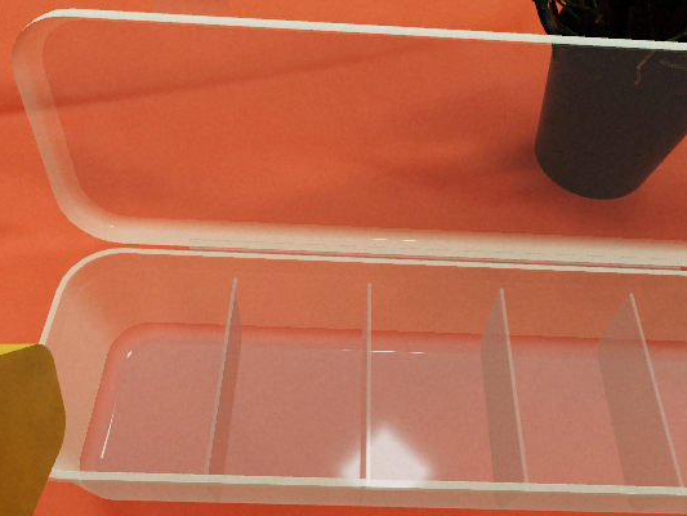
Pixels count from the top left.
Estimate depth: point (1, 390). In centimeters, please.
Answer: 7.2
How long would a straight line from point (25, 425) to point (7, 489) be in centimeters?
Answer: 0.7
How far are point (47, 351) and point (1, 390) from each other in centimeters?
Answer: 0.9
